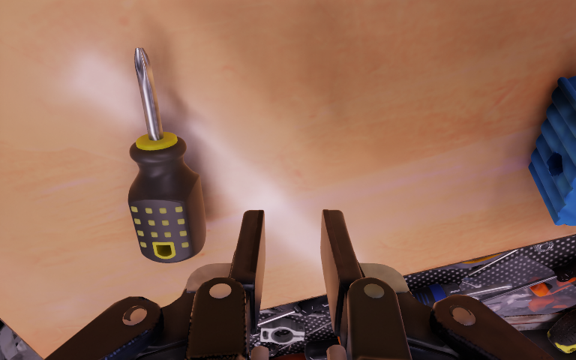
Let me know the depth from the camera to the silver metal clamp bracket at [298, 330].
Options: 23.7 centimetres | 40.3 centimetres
40.3 centimetres
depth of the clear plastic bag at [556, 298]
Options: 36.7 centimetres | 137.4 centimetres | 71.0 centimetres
36.7 centimetres
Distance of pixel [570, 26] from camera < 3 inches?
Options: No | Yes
No
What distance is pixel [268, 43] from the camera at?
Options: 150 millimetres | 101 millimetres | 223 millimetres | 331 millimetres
150 millimetres
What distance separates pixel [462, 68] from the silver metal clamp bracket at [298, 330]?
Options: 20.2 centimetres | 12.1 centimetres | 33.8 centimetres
33.8 centimetres
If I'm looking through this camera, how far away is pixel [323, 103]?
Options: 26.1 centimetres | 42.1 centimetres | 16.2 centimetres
16.2 centimetres
